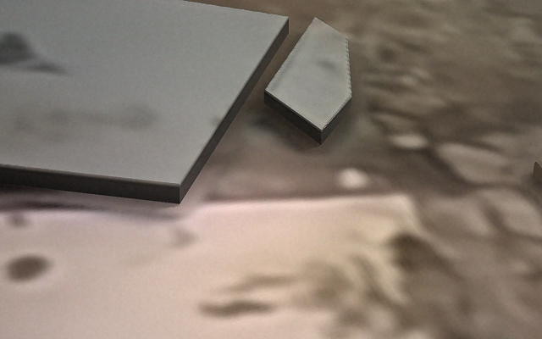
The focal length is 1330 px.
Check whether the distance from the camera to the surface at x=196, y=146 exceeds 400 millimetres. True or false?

true

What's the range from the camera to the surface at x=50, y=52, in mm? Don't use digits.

five hundred thirty-eight millimetres

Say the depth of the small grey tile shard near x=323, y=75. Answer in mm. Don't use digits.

five hundred twenty-eight millimetres

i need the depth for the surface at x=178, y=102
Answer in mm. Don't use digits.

five hundred six millimetres

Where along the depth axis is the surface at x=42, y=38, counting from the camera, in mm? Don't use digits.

five hundred forty-eight millimetres

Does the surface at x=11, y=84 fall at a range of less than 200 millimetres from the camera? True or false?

false

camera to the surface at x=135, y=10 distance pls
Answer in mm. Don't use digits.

five hundred sixty-nine millimetres

